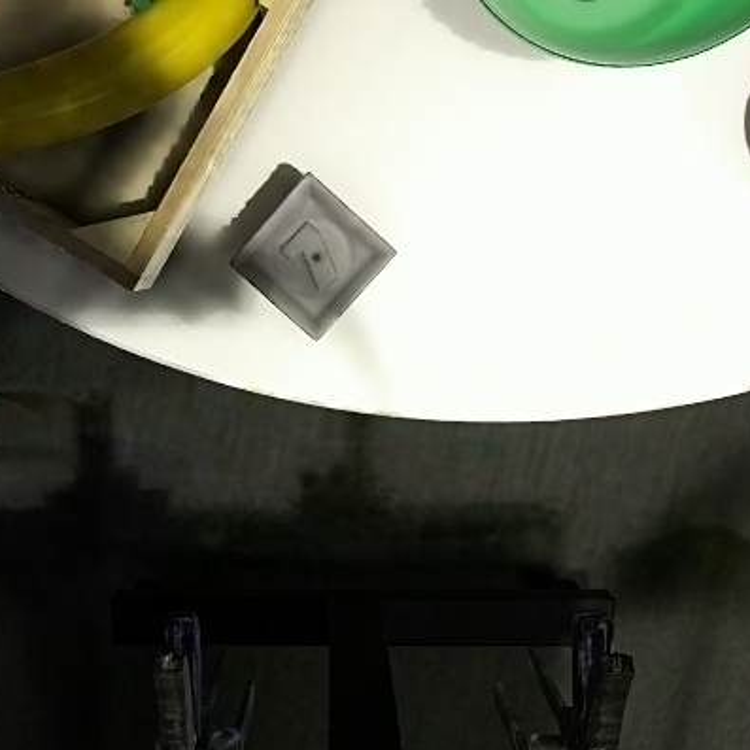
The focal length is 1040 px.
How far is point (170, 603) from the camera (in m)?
1.230
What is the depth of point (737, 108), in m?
0.498
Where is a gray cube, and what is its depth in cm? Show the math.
Location: (299, 278)
Edges: (272, 302), (353, 211)
Size in pixels = √((353 - 272)² + (302 - 211)²) = 122 px
Physical size ≈ 5.4 cm
Distance from the camera = focal length · physical size / size in pixels = 1040 · 5.4 / 122 = 46.0 cm
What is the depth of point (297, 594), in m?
1.229
